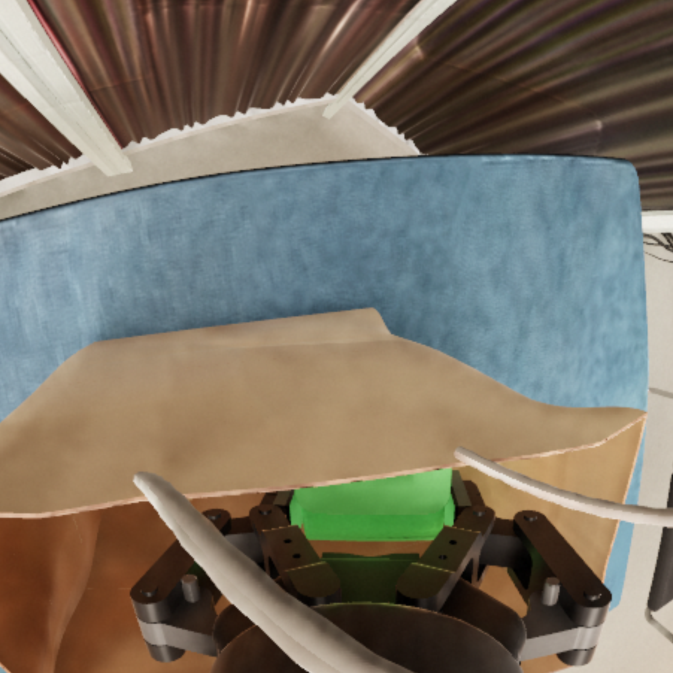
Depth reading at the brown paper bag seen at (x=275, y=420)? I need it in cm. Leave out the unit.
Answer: 14.0
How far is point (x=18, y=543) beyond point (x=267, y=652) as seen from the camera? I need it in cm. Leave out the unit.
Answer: 5.5
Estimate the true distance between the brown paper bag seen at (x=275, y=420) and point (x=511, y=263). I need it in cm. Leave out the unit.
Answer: 32.5
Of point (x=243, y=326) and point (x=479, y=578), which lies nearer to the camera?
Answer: point (x=479, y=578)
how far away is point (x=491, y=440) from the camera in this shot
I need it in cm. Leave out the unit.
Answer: 12.5
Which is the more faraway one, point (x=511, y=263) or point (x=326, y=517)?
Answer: point (x=511, y=263)
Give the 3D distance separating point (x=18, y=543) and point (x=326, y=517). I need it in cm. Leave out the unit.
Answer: 12.7
